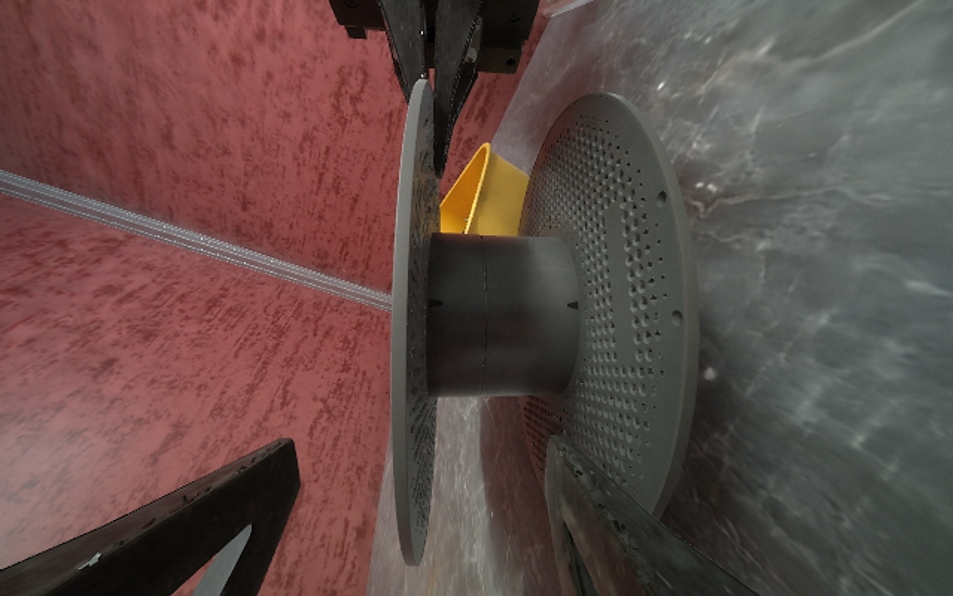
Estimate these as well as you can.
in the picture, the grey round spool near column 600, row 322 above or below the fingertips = above
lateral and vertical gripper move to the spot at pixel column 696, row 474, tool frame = right by 9.7 cm; down by 3.8 cm
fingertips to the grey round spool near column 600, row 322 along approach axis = 4.0 cm
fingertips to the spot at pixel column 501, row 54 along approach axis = 14.7 cm
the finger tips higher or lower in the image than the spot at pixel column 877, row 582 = higher
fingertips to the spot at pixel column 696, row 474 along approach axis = 3.2 cm
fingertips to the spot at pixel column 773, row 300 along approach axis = 4.7 cm
